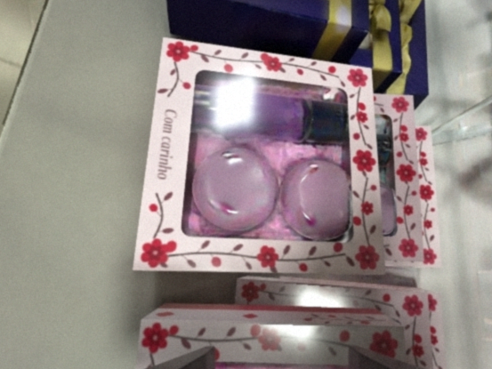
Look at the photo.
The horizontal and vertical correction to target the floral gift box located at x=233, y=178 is 3.2 centimetres to the left and 8.4 centimetres up.
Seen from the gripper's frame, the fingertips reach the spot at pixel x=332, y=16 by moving 4.4 centimetres to the right, 22.3 centimetres up and 9.9 centimetres forward.
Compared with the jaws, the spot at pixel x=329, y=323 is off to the right.
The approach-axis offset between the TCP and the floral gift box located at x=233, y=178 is 6.0 centimetres.
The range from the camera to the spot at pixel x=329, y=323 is 16.2 centimetres.
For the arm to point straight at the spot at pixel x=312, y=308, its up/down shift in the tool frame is 1.4 centimetres down.
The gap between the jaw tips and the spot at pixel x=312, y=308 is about 8.6 centimetres.
